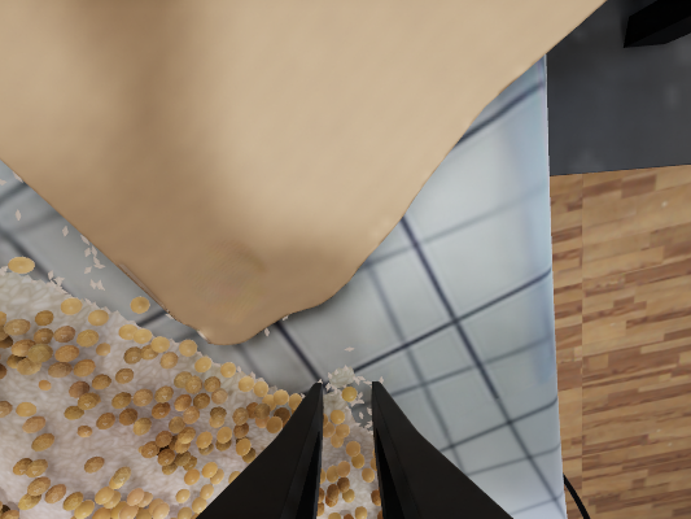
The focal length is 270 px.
> Please estimate how far the spot at pixel (64, 465) lies from the spot at pixel (550, 274). Give it in centimeters.
20.3 cm
> the depth at the spot at pixel (232, 18)? Give it in centimeters.
7.2 cm
> Estimate the camera's range to the spot at pixel (38, 201). Give it in centimeters.
9.1 cm
> What's the z-distance of the spot at pixel (14, 269) from the camera? Give it in centimeters.
9.2 cm
> Which of the spot at pixel (14, 51) and the spot at pixel (70, 446) is the camera farther from?
The spot at pixel (70, 446)
> Give me the range from the camera to the spot at pixel (64, 465). Give it in centimeters.
10.8 cm
> Tell me the distance from the camera to the spot at pixel (550, 274). Give it in centimeters.
9.8 cm
> how far is it the spot at pixel (38, 201) to the spot at pixel (14, 269)
Give it in centimeters.
2.4 cm
